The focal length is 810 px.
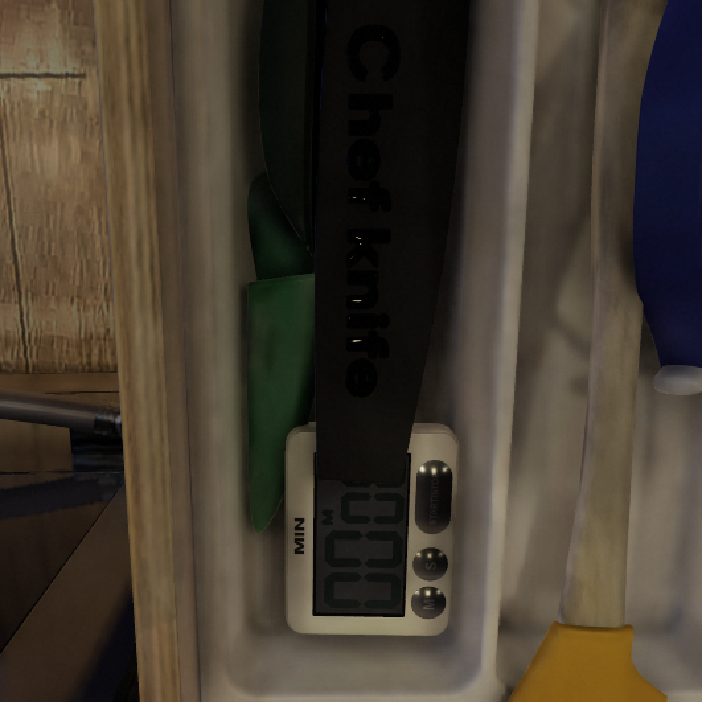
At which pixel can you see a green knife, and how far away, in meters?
[290,19], 0.264 meters

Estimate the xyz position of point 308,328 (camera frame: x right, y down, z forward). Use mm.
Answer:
(-15, -7, 278)

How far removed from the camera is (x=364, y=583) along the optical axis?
0.944 ft

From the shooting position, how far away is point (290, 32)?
0.265 metres

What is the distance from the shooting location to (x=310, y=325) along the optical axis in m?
0.278

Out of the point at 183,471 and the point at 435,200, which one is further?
the point at 435,200

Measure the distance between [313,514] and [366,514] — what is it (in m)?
0.019

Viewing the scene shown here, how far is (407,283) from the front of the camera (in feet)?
0.906

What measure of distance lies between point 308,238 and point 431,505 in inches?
3.96

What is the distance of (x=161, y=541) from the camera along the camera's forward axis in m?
0.212

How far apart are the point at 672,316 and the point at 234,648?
18.3 cm

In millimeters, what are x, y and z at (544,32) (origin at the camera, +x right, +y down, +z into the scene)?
(62, -101, 285)

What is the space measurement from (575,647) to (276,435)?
0.123 metres

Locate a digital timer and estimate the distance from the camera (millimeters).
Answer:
(378,557), 287 millimeters

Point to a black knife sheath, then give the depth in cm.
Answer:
(401, 9), 27.3 cm

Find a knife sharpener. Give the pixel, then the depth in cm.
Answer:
(688, 98), 24.1 cm

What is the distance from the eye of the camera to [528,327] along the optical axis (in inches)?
11.68

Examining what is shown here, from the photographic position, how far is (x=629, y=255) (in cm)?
26.3

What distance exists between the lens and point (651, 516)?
0.309 m
